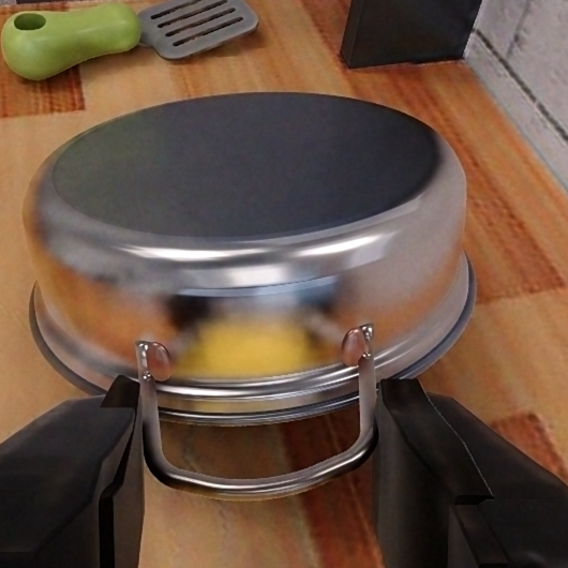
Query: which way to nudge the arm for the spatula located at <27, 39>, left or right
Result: left
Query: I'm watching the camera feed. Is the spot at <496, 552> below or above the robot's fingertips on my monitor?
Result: below
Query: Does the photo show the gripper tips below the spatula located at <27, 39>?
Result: yes
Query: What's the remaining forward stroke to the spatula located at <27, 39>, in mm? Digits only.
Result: 125
